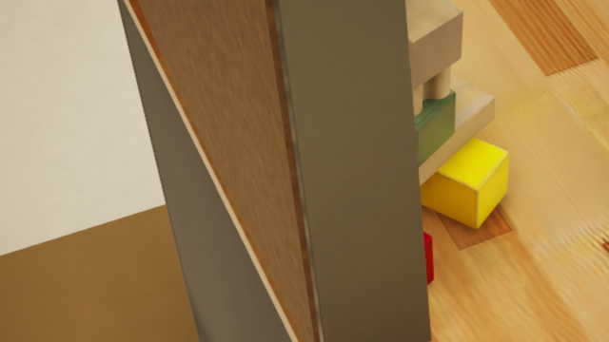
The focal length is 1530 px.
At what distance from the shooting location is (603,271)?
0.694 metres

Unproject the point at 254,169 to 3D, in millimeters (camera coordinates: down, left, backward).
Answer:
(-1, 21, -650)

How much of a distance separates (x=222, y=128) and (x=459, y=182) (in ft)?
0.363

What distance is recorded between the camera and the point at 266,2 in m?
0.513

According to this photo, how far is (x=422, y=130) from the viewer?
2.191 feet

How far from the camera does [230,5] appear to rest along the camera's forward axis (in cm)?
57.3

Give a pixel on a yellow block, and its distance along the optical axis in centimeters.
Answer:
[471,181], 69.7 centimeters

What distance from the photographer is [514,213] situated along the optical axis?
721mm

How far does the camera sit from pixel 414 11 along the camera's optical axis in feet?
2.079

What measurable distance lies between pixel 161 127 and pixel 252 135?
31.4 cm

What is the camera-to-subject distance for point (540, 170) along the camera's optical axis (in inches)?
29.05

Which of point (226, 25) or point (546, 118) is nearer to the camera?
point (226, 25)

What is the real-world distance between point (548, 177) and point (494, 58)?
0.282 feet

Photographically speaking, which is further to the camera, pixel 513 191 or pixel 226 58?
pixel 513 191

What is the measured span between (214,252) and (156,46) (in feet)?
0.445

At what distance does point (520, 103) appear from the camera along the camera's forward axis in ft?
2.523

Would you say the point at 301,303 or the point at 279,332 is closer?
the point at 301,303

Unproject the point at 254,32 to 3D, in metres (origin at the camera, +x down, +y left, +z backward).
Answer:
(-0.049, 0.018, -0.548)
